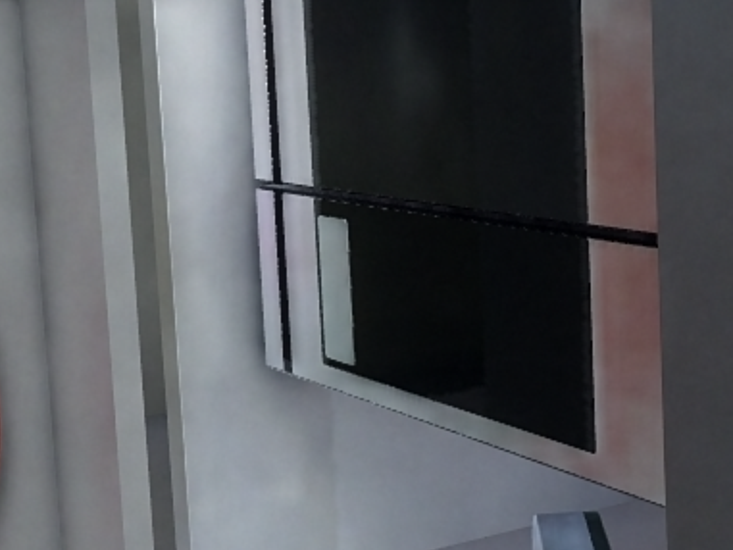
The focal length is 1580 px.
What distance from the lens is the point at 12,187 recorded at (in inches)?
25.88

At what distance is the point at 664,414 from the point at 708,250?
5.0cm

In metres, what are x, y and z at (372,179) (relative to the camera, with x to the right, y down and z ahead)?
(0.002, -0.040, 0.661)

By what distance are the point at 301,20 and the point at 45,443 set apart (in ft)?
0.705

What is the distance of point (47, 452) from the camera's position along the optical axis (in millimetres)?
679

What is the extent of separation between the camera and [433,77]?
0.611 metres

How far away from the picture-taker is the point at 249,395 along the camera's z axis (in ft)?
2.567

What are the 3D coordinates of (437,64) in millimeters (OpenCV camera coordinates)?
(28, -81, 607)

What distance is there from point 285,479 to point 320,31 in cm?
23.9

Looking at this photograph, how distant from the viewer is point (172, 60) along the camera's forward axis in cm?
74.1

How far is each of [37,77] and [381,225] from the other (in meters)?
0.153

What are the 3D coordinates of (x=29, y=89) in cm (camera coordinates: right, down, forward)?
(-13.9, -7.7, 65.1)

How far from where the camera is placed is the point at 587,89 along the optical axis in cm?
53.1

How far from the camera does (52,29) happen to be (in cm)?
62.0

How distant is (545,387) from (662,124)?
18.0 centimetres

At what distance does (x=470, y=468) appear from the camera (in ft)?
2.815

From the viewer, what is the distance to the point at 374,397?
2.244 ft
